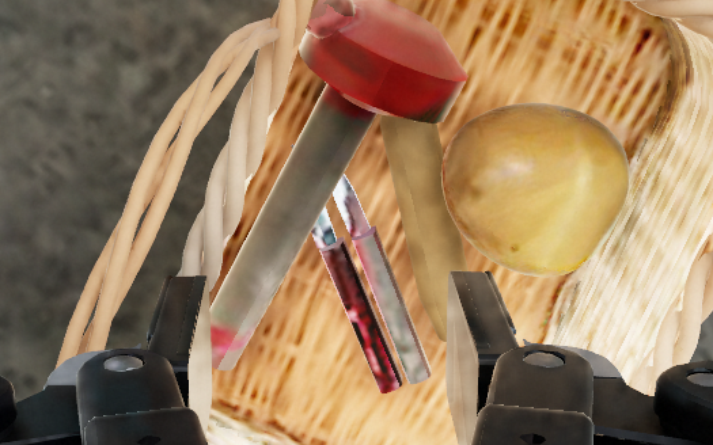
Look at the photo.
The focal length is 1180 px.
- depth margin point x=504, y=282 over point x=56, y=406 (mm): 318
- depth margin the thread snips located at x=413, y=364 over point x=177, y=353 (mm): 307
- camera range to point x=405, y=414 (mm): 480
